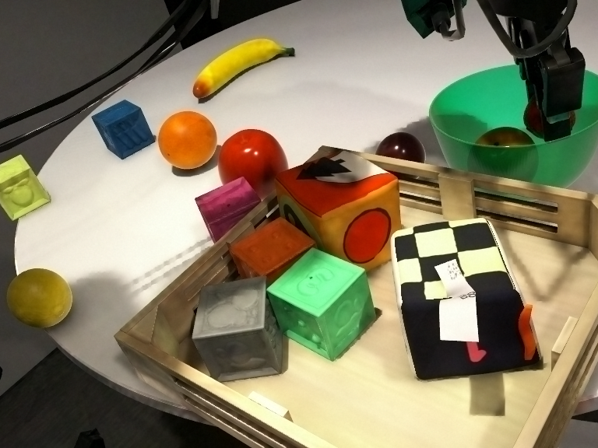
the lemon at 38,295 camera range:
0.548 metres
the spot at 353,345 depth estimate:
0.464 metres
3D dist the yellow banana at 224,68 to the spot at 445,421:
0.686 metres
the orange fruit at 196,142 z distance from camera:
0.718 metres
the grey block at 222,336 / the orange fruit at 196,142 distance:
0.341 metres
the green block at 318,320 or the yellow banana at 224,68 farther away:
the yellow banana
